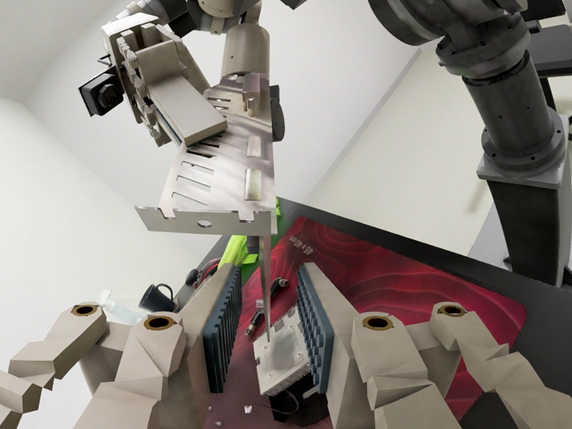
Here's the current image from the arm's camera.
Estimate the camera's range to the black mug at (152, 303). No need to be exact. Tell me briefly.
Depth: 71 centimetres.

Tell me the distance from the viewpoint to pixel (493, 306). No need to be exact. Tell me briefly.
Maybe 16 centimetres.

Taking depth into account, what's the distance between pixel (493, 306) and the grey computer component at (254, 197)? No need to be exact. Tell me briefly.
It's about 21 centimetres.

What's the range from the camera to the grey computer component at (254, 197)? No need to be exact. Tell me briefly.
It's roughly 9 centimetres from the lens.

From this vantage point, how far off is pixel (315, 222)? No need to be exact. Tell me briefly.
Approximately 47 centimetres.

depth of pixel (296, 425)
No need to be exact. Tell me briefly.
Looks like 21 centimetres.

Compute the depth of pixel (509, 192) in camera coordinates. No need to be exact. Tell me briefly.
I'd estimate 28 centimetres.

